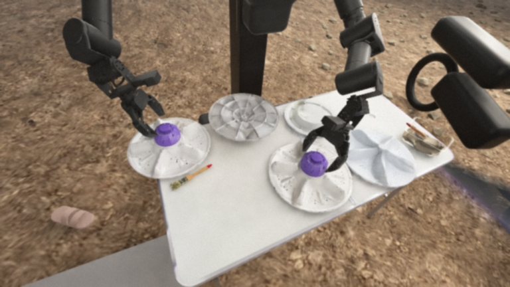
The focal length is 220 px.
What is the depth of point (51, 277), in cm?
112.9
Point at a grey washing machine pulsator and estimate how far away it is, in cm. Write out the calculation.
Pixel: (240, 117)
Edge pixels: (208, 117), (278, 117)
Apparent size = 278 - 208 = 70 px
True size ≈ 30.7 cm
Distance = focal length × true size / apparent size = 220 × 30.7 / 70 = 96.5 cm
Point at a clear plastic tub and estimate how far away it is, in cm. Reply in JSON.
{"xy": [419, 123], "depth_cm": 103.1}
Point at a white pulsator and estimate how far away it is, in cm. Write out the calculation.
Pixel: (165, 155)
Edge pixels: (127, 148), (209, 148)
Apparent size = 209 - 127 = 82 px
True size ≈ 31.6 cm
Distance = focal length × true size / apparent size = 220 × 31.6 / 82 = 84.8 cm
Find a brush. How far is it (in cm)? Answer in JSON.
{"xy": [182, 181], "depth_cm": 78.6}
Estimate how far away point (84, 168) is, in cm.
160.2
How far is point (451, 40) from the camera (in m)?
1.792
